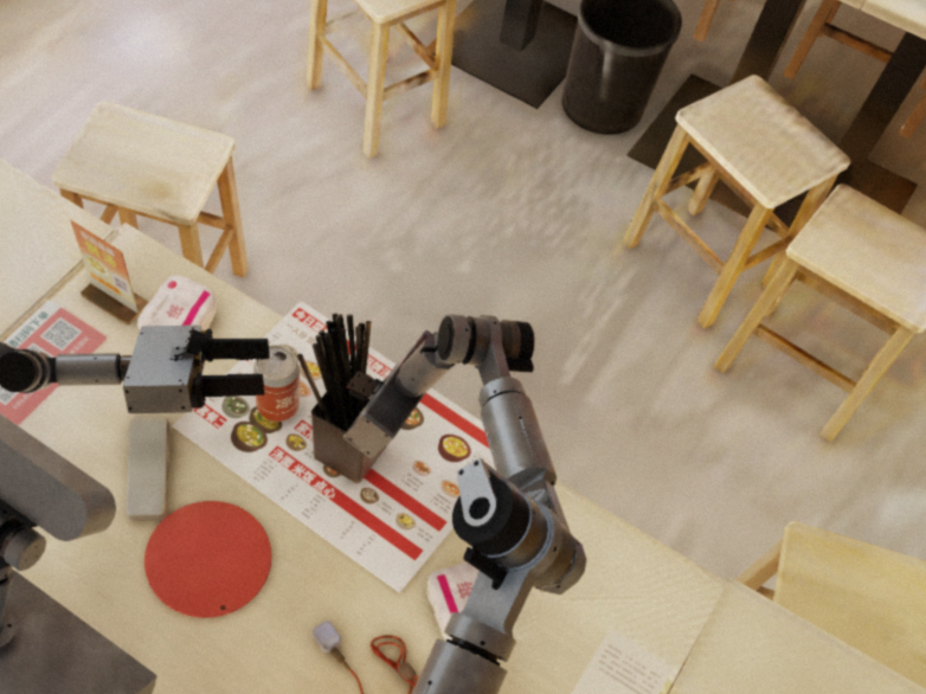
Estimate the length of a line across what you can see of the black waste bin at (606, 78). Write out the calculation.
True span: about 24.4 cm
Edge pixels: (573, 42), (661, 72)
Apparent span = sqrt((661 - 573)^2 + (72 - 42)^2) = 93 px
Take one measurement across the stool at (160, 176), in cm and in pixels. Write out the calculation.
True span: about 39.2 cm
Edge pixels: (76, 136), (240, 214)
Apparent span = sqrt((240 - 76)^2 + (214 - 136)^2) = 182 px
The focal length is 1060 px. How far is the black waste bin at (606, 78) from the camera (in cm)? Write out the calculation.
Depth = focal length * true span / apparent span = 1060 * 24.4 / 93 = 278.1 cm
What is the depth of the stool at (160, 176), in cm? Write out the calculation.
Depth = focal length * true span / apparent span = 1060 * 39.2 / 182 = 228.3 cm
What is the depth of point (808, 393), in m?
2.564
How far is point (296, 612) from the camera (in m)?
1.450
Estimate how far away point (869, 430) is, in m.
2.524
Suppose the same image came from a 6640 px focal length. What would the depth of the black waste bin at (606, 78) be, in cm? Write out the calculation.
Depth = focal length * true span / apparent span = 6640 * 24.4 / 93 = 1742.1 cm
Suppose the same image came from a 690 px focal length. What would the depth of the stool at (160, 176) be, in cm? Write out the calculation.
Depth = focal length * true span / apparent span = 690 * 39.2 / 182 = 148.6 cm
